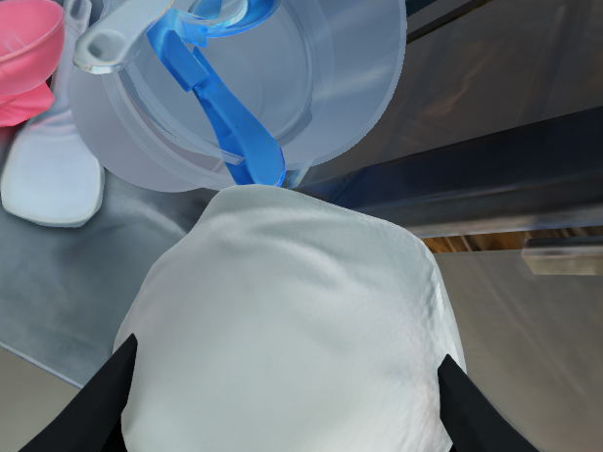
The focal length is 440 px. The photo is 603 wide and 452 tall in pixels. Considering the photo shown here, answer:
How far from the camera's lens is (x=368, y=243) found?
105mm

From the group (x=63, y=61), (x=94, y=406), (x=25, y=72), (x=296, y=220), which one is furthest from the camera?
(x=63, y=61)

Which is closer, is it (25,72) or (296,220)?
(296,220)

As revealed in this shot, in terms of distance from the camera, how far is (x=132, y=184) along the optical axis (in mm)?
400

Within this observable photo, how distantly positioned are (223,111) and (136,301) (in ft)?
0.521

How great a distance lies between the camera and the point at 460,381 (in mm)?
92

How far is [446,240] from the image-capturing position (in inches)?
18.18

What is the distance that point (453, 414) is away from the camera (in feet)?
0.285

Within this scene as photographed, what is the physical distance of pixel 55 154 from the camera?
0.358 m

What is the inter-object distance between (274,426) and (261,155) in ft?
0.534

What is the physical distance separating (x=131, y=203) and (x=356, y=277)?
345 millimetres

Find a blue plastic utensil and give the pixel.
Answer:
(266,0)

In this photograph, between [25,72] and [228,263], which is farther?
[25,72]

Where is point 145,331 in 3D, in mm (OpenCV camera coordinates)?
(-39, 26, 106)

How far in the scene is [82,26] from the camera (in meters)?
0.369

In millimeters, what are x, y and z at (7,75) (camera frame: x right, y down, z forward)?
(-194, -99, 288)

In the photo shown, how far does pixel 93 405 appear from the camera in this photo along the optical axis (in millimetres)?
86

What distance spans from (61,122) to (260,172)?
23.3 cm
